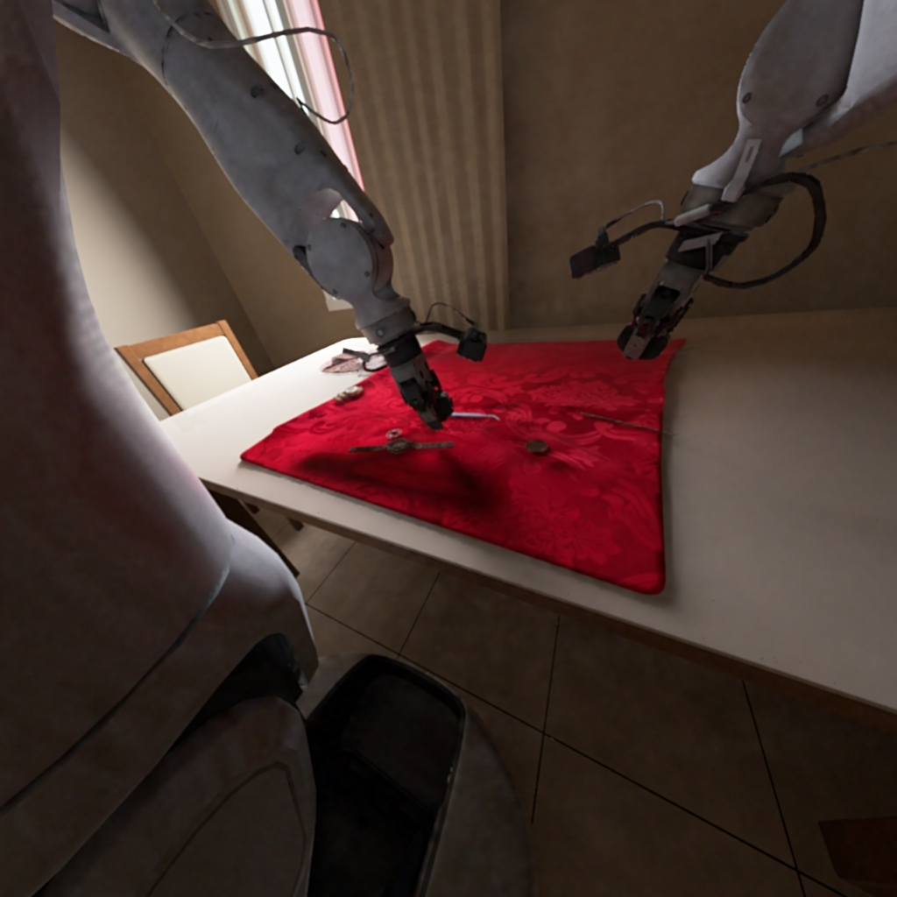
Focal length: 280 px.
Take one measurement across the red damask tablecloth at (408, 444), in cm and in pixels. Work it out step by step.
Actual span ≈ 73.6 cm
Edge pixels: (270, 432), (661, 466)
Span in the image = sqrt((661 - 270)^2 + (466 - 432)^2) = 392 px
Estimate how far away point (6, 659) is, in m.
0.09
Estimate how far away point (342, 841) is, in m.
0.47
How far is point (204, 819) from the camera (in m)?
0.14
